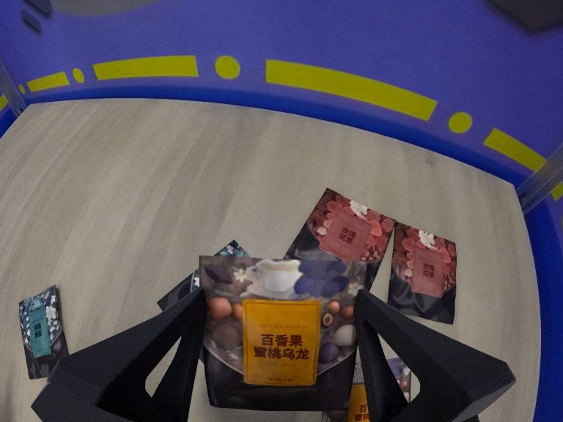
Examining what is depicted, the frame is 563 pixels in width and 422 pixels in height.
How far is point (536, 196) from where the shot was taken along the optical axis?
25.5 centimetres

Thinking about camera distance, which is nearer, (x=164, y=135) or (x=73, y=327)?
(x=73, y=327)

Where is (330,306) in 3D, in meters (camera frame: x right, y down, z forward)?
(0.024, 0.046, 0.112)

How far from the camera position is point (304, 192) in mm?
250

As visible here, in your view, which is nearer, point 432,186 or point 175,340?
point 175,340

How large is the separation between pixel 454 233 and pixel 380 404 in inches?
9.15

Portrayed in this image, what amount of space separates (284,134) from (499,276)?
0.32 metres

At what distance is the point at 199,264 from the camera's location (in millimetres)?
113

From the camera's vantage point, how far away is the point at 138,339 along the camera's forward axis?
57mm

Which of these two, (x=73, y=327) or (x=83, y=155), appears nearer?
(x=73, y=327)

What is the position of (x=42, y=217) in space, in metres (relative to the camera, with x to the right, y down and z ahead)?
(-0.313, 0.008, 0.216)

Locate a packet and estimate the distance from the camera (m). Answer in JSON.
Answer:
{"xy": [284, 356], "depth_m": 0.107}

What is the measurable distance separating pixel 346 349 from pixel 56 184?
1.275ft

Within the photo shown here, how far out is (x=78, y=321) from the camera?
16.4cm

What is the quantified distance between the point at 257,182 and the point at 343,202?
3.57 inches

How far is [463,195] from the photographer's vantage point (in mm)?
263

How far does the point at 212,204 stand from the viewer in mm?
238

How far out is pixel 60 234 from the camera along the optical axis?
8.14 inches
